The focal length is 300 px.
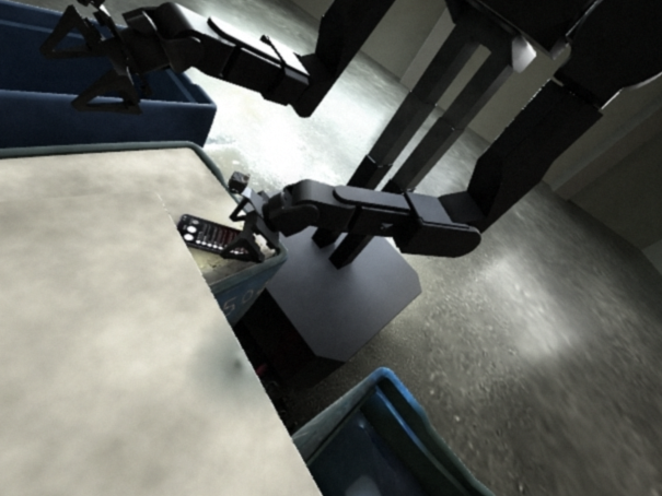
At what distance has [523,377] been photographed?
1507mm

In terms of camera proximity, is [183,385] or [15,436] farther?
[183,385]

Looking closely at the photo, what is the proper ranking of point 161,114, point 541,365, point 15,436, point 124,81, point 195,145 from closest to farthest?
1. point 15,436
2. point 124,81
3. point 195,145
4. point 161,114
5. point 541,365

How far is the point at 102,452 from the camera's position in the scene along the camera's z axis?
0.882 feet

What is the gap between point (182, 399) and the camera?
1.054 ft

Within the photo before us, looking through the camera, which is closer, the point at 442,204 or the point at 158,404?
the point at 158,404

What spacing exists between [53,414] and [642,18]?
2.494 feet

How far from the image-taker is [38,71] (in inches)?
33.97

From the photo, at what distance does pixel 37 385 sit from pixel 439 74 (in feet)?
2.597

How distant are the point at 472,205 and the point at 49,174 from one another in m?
0.776

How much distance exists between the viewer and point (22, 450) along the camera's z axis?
248 millimetres

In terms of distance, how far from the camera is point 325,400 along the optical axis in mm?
960

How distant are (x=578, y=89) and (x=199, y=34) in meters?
0.552

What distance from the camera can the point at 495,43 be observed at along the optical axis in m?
0.571

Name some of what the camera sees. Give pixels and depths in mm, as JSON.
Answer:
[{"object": "teal plastic tub", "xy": [429, 462], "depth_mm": 564}]

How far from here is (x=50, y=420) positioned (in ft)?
0.875

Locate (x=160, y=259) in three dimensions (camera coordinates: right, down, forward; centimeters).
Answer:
(-22.9, 1.5, 40.9)

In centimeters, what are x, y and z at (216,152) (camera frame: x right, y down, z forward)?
(-55.7, -46.5, 147.8)
